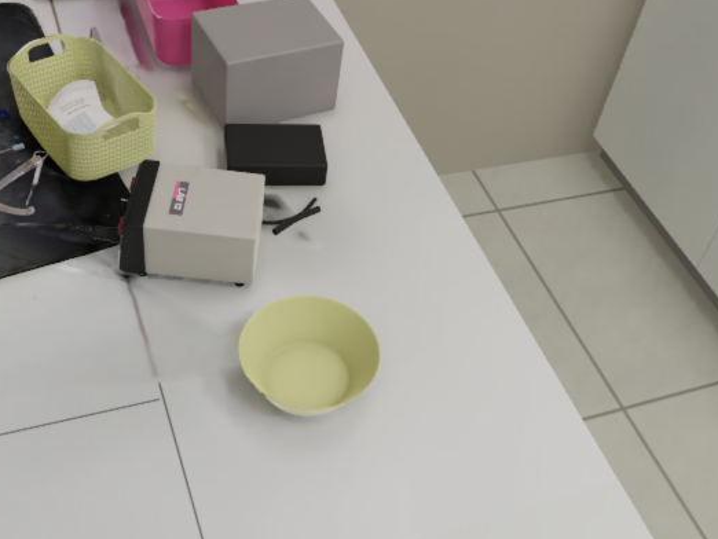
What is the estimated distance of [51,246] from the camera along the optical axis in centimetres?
102.4

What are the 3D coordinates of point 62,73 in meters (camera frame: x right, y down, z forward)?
(-0.367, -0.243, 1.168)

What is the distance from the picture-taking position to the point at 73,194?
108.1 cm

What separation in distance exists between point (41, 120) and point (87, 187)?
90mm

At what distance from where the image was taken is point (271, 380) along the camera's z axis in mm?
942

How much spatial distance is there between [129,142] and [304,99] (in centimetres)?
24.4

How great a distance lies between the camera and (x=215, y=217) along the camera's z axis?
974 mm

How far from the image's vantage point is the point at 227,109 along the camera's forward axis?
115.9 cm

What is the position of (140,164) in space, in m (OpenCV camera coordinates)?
(-0.236, -0.114, 1.019)

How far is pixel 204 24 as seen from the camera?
1.156 m

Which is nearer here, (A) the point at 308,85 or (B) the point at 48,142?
(B) the point at 48,142

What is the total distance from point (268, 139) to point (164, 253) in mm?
232

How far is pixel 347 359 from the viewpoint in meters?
0.964

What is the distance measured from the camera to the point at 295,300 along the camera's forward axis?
959 millimetres

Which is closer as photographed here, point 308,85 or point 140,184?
point 140,184

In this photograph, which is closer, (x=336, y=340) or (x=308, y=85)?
(x=336, y=340)

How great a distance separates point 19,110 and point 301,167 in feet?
1.127
